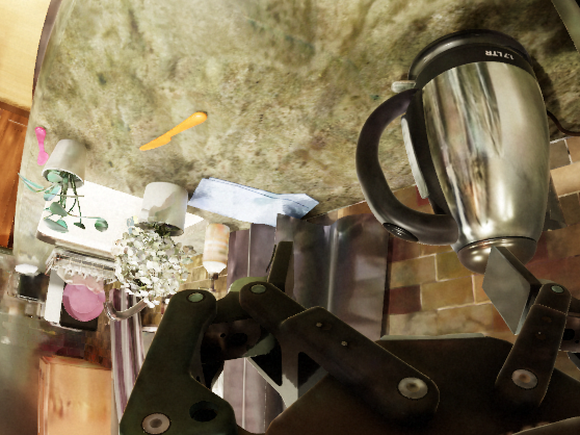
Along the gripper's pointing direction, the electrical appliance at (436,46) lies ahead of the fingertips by 10.1 in.
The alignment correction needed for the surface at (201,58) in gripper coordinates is 6.9 in left and 4.4 in up.
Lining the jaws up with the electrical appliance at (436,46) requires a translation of 3.6 in right and 4.8 in up.
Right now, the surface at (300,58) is 12.5 in from the gripper tips.
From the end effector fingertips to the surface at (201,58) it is 14.0 in.
